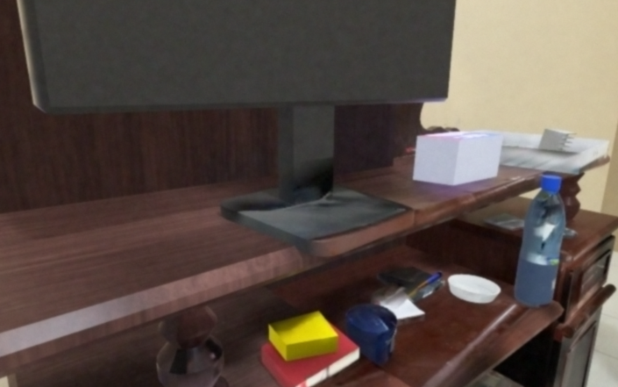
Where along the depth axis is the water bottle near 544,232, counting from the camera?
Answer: 70.7 centimetres
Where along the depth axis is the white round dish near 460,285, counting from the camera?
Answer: 81.9 centimetres
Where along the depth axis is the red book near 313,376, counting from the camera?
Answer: 42.3 centimetres
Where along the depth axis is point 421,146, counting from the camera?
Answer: 64.4 centimetres
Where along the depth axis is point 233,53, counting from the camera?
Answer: 39.3 centimetres
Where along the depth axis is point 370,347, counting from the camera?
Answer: 58.0 centimetres
